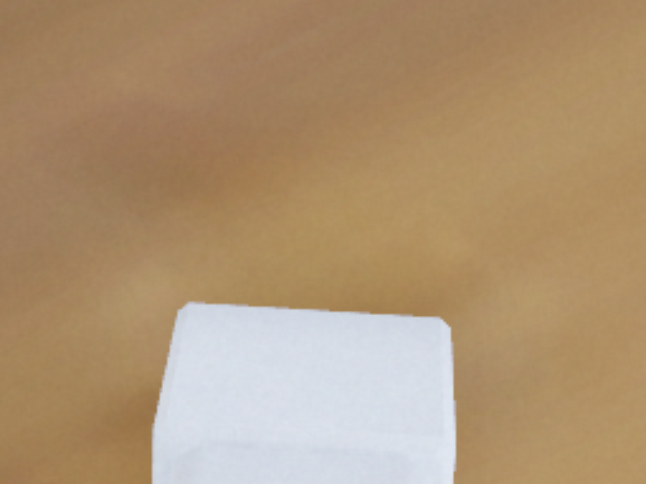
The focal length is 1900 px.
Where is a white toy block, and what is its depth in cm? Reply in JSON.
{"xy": [272, 470], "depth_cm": 12.3}
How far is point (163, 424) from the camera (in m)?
0.125
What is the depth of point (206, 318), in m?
0.137
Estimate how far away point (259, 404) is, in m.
0.127
